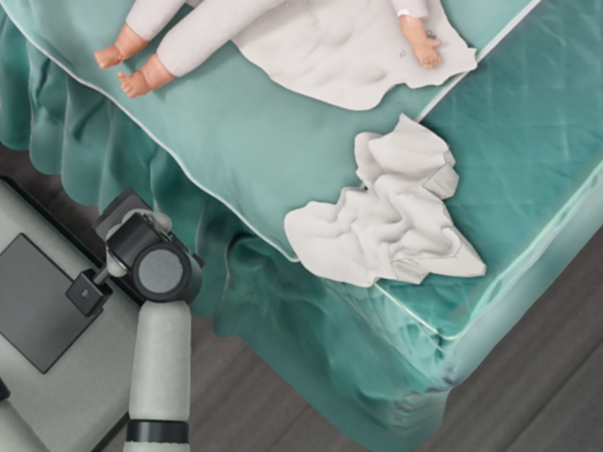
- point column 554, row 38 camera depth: 1.3 meters
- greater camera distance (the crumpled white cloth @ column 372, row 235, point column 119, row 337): Point column 119, row 337
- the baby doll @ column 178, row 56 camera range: 1.3 meters
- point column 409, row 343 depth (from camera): 1.3 meters
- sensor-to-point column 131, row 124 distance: 1.4 meters
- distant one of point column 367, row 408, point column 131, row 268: Point column 367, row 408
